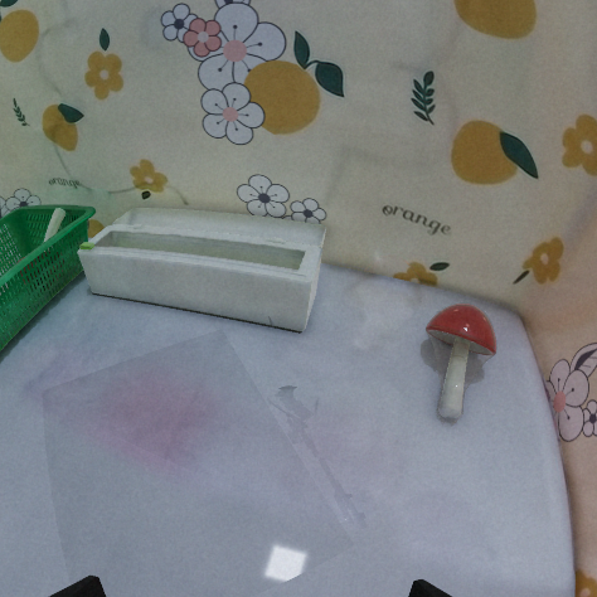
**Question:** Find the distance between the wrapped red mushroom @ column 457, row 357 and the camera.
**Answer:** 360 mm

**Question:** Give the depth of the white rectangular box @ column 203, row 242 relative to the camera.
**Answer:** 487 mm

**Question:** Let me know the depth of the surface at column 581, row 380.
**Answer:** 320 mm

